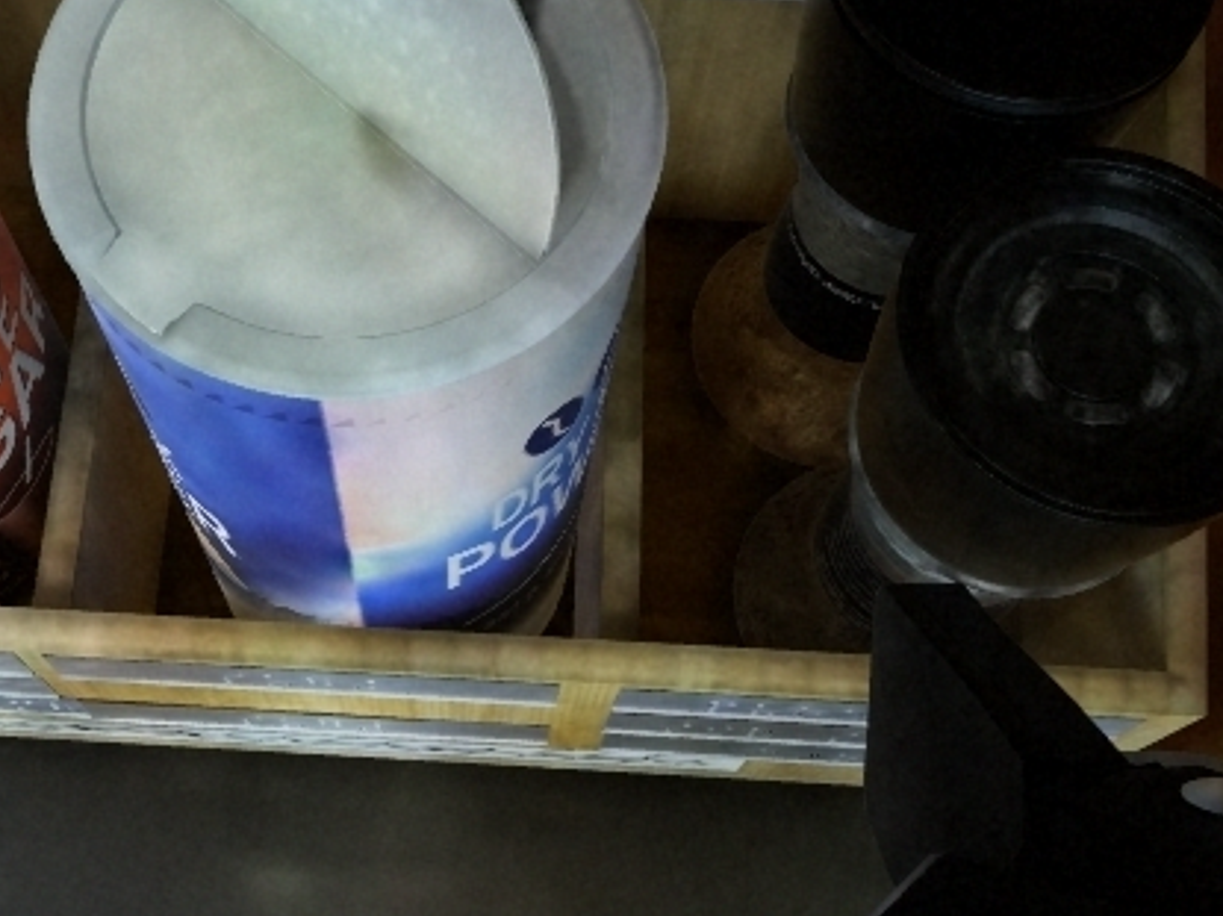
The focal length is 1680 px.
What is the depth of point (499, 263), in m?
0.195
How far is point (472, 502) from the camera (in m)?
0.236
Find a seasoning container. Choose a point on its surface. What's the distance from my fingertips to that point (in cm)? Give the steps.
Where the fingertips would meet: at (380, 623), depth ≈ 15.6 cm
Seasoning container: at (1088, 434), depth ≈ 23.3 cm
Forward = object depth − fingertip depth = 23.3 − 15.6 = 7.7 cm
Right of the fingertips ≈ 9.6 cm
Down from the fingertips ≈ -1.8 cm
Straight-line distance = √(forward² + right² + down²) = √(7.7² + 9.6² + (-1.8)²) = 12.4 cm
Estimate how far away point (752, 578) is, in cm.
35.3
